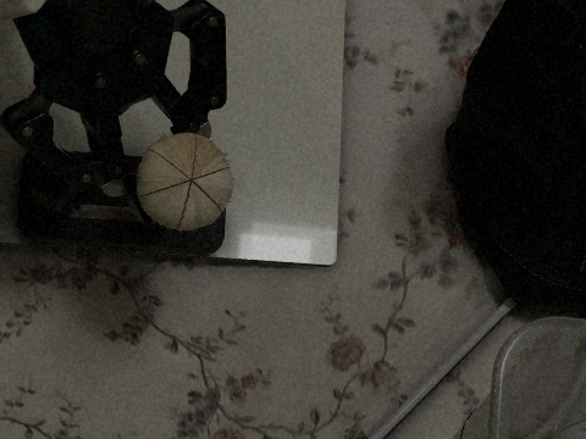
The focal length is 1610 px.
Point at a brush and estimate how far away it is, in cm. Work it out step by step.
Pixel: (194, 182)
Edges: (144, 152), (223, 212)
Apparent size = √((223 − 144)² + (212 − 152)²) = 99 px
Actual size ≈ 5.7 cm
Distance = focal length × actual size ÷ apparent size = 1610 × 5.7 ÷ 99 = 92.7 cm
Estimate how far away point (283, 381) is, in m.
1.070
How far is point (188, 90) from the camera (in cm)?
92.9
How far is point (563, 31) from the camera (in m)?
0.884
